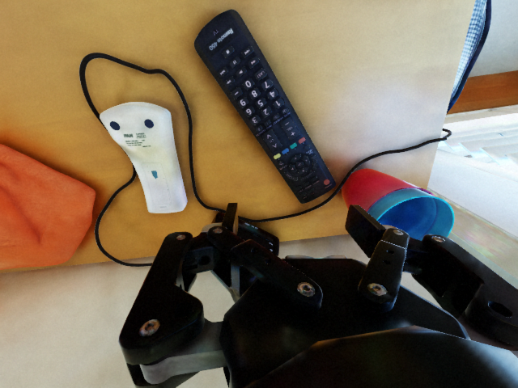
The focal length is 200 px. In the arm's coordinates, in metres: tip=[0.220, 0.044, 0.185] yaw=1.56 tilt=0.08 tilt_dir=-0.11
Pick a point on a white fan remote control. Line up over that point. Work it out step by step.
White fan remote control: pixel (139, 121)
Where the gripper would land: (278, 171)
Offset right in the image ≈ -0.145 m
Offset up in the image ≈ 0.056 m
Image right, in the arm's axes = (cos(yaw), sin(yaw)) = (cos(1.56), sin(1.56)) = (0.011, 1.000)
Image up, in the arm's axes = (-sin(yaw), cos(yaw)) = (-1.000, 0.011)
Move = offset right × image right + offset up × image up = -0.145 × (0.011, 1.000) + 0.056 × (-1.000, 0.011) = (-0.058, -0.144) m
New position = tip + move = (0.220, 0.044) + (-0.058, -0.144) = (0.162, -0.100) m
Distance to move = √((-0.058)² + (-0.144)²) = 0.155 m
Lined up before the move (within 0.02 m)? 0.155 ≥ 0.02, so no
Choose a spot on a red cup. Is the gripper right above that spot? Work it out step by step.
Red cup: pixel (356, 191)
Where the gripper would land: (278, 171)
Offset right in the image ≈ 0.085 m
Offset up in the image ≈ -0.011 m
Image right, in the arm's axes = (cos(yaw), sin(yaw)) = (cos(1.56), sin(1.56)) = (0.011, 1.000)
Image up, in the arm's axes = (-sin(yaw), cos(yaw)) = (-1.000, 0.011)
Move = offset right × image right + offset up × image up = 0.085 × (0.011, 1.000) + (-0.011) × (-1.000, 0.011) = (0.012, 0.085) m
New position = tip + move = (0.220, 0.044) + (0.012, 0.085) = (0.232, 0.129) m
Distance to move = √(0.012² + 0.085²) = 0.086 m
Lined up (within 0.02 m)? 0.086 ≥ 0.02, so no
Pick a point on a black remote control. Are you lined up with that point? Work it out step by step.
Black remote control: pixel (222, 35)
Where the gripper would land: (278, 171)
Offset right in the image ≈ -0.062 m
Offset up in the image ≈ 0.132 m
Image right, in the arm's axes = (cos(yaw), sin(yaw)) = (cos(1.56), sin(1.56)) = (0.011, 1.000)
Image up, in the arm's axes = (-sin(yaw), cos(yaw)) = (-1.000, 0.011)
Move = offset right × image right + offset up × image up = -0.062 × (0.011, 1.000) + 0.132 × (-1.000, 0.011) = (-0.133, -0.061) m
New position = tip + move = (0.220, 0.044) + (-0.133, -0.061) = (0.087, -0.017) m
Distance to move = √((-0.133)² + (-0.061)²) = 0.146 m
Lined up (within 0.02 m)? 0.146 ≥ 0.02, so no
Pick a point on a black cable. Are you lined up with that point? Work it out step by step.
Black cable: pixel (82, 78)
Where the gripper would land: (278, 171)
Offset right in the image ≈ -0.190 m
Offset up in the image ≈ 0.092 m
Image right, in the arm's axes = (cos(yaw), sin(yaw)) = (cos(1.56), sin(1.56)) = (0.011, 1.000)
Image up, in the arm's axes = (-sin(yaw), cos(yaw)) = (-1.000, 0.011)
Move = offset right × image right + offset up × image up = -0.190 × (0.011, 1.000) + 0.092 × (-1.000, 0.011) = (-0.094, -0.189) m
New position = tip + move = (0.220, 0.044) + (-0.094, -0.189) = (0.126, -0.145) m
Distance to move = √((-0.094)² + (-0.189)²) = 0.211 m
Lined up (within 0.02 m)? 0.211 ≥ 0.02, so no
